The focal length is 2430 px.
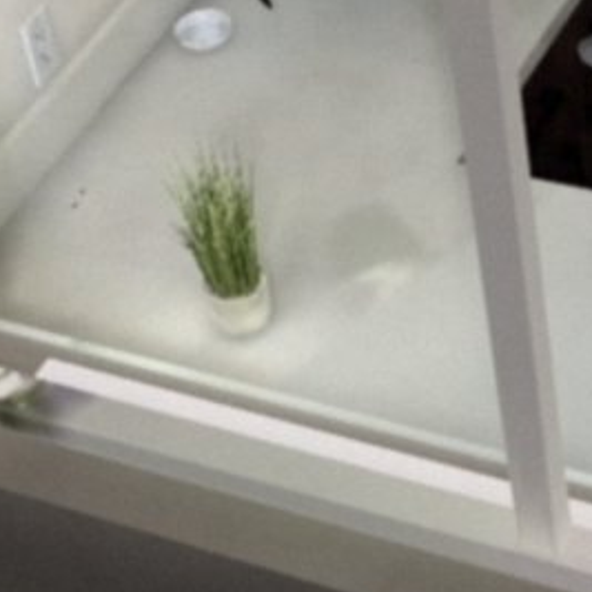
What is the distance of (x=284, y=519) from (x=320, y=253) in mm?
613

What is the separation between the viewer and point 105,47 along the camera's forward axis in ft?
12.426

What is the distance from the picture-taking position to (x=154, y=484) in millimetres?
3041

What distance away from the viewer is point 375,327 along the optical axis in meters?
3.346

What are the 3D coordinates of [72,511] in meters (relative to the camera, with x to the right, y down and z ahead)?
(-0.279, 0.268, 3.033)

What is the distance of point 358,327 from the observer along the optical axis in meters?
3.352

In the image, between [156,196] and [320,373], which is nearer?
[320,373]

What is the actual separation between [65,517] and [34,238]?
667 mm

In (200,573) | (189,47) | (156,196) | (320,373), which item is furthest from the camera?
(189,47)

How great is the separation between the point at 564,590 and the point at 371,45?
4.138 ft

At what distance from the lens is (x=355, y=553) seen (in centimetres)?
290.7

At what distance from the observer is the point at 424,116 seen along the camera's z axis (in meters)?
3.674

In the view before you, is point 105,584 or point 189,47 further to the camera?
point 189,47

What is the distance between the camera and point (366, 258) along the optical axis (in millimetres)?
3455

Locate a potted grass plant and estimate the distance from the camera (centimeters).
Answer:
[227, 289], 334.1 centimeters

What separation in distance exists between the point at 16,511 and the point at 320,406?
1.342ft

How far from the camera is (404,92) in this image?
3.726m

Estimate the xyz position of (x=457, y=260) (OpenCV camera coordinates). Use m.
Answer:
(0.226, -0.050, 3.422)
